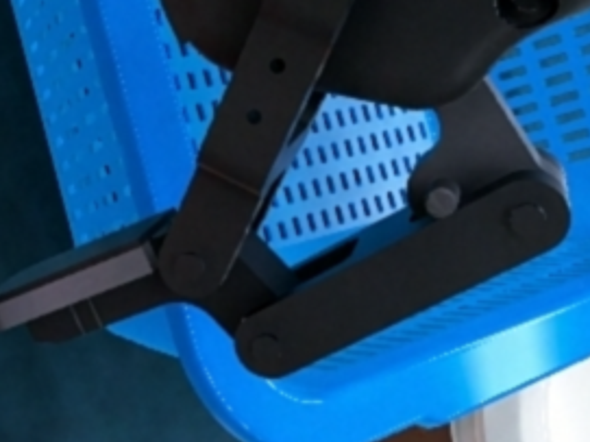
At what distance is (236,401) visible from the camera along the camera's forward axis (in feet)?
0.806

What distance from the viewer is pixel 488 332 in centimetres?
30.8

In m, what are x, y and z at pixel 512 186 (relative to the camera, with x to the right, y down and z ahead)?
(0.032, -0.005, 0.172)

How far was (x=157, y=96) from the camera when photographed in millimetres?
246

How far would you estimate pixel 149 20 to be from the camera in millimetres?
249

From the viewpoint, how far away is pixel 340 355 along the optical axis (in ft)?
0.986

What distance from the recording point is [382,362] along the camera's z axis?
28.7cm

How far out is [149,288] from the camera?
0.638 ft

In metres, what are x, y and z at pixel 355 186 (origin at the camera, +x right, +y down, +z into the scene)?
(0.023, -0.014, 0.432)

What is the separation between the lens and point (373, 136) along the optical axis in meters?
0.445

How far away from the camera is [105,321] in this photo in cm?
19.8
